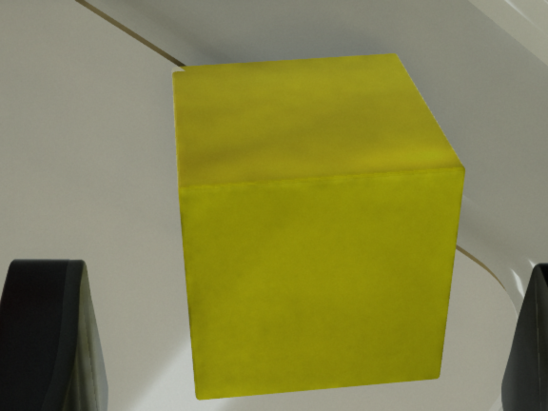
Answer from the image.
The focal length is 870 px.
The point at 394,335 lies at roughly 0.09 m from the camera.
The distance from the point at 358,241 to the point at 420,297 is 0.01 m.
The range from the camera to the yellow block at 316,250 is 0.08 m.
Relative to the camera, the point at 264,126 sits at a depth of 0.08 m.
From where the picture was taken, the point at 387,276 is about 0.08 m away.
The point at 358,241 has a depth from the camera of 0.08 m.
